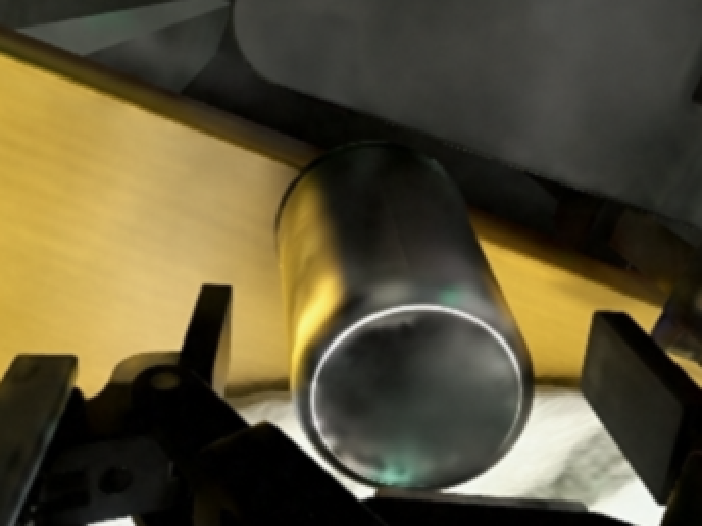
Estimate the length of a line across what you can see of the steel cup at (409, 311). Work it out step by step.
Physical size ≈ 4.9 cm
Edges: (288, 364), (493, 275)
Apparent size = √((493 - 288)² + (364 - 275)²) = 223 px
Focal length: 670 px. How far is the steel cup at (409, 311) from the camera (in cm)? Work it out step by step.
Depth = focal length · physical size / apparent size = 670 · 4.9 / 223 = 14.7 cm
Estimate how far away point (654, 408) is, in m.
0.127
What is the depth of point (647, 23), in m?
0.202
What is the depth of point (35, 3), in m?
0.933
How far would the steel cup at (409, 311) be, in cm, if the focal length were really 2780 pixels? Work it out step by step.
Depth = focal length · physical size / apparent size = 2780 · 4.9 / 223 = 61.1 cm
